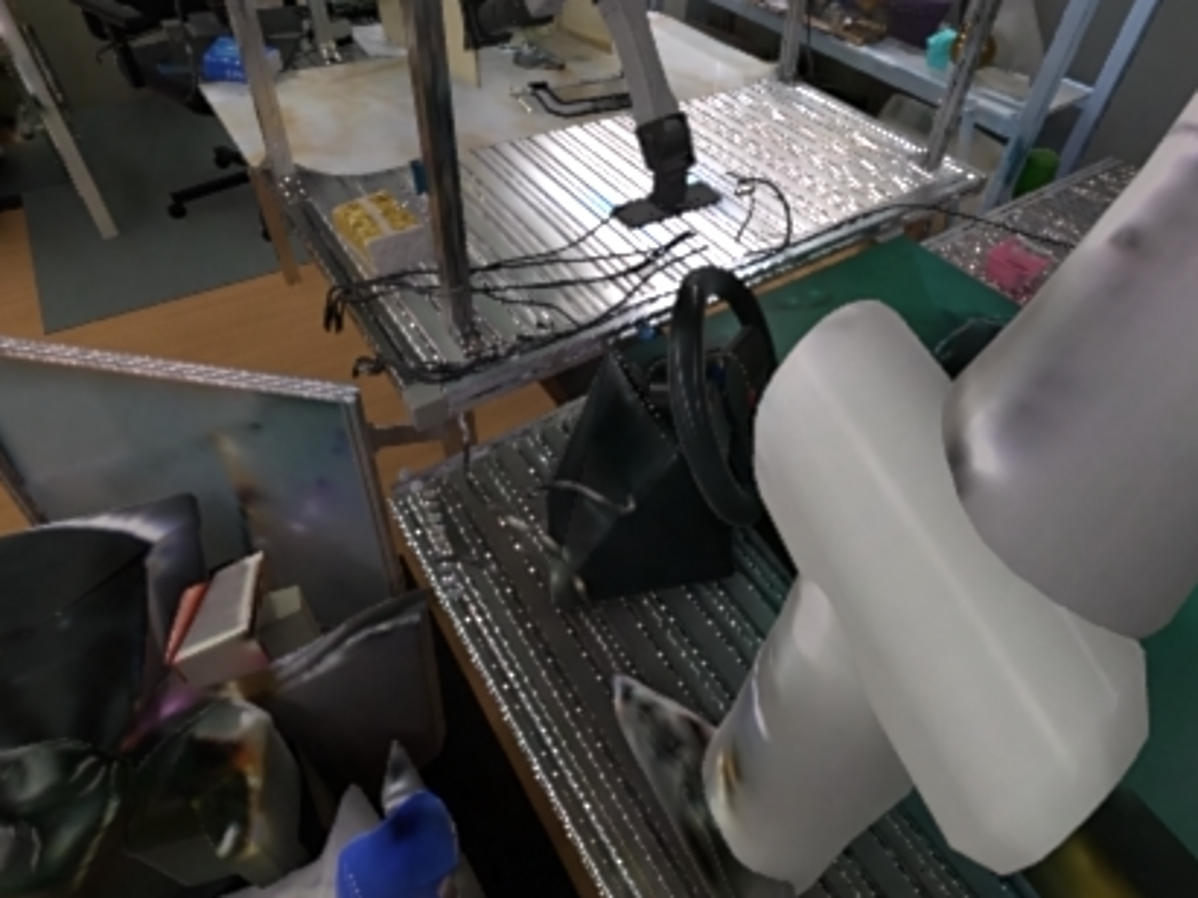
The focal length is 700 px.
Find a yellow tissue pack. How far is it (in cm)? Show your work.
Pixel: (409, 246)
Edge pixels: (352, 201), (416, 264)
Size in pixels = sqrt((416 - 352)**2 + (264 - 201)**2) = 90 px
True size ~ 13.6 cm
Depth = focal length * true size / size in pixels = 700 * 13.6 / 90 = 105.8 cm
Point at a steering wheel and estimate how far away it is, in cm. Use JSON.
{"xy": [663, 543], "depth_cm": 68.8}
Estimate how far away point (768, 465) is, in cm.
39.1
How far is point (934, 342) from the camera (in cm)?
105.7
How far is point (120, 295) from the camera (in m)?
2.01
